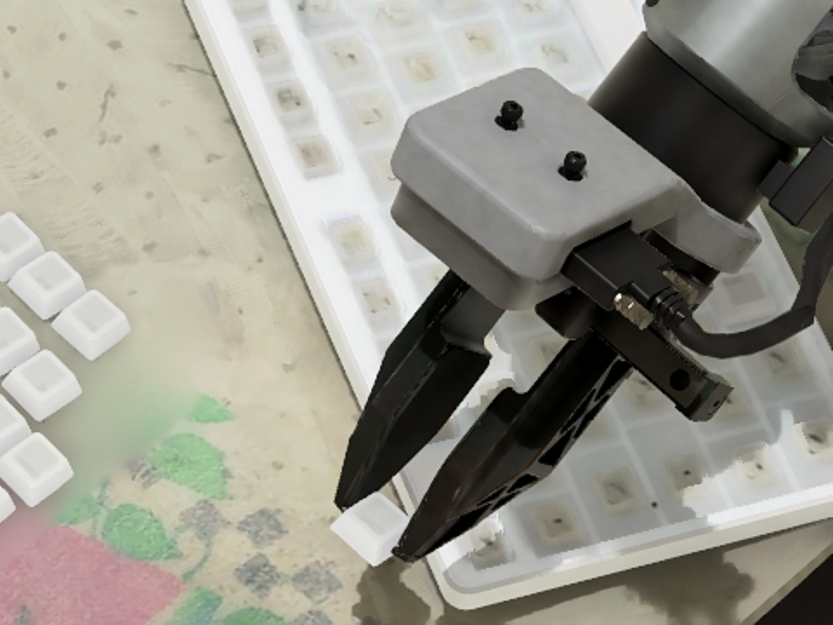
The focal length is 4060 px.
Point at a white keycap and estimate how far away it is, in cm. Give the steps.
Position in the image: (382, 533)
Edge pixels: (354, 548), (395, 507)
Size in the image = √((395 − 354)² + (548 − 507)²) = 58 px
Real size ≈ 1.5 cm
Distance from the camera = focal length × real size ÷ size in the image = 4060 × 1.5 ÷ 58 = 105.0 cm
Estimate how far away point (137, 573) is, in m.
1.07
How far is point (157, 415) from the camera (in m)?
1.09
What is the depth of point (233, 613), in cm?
106.2
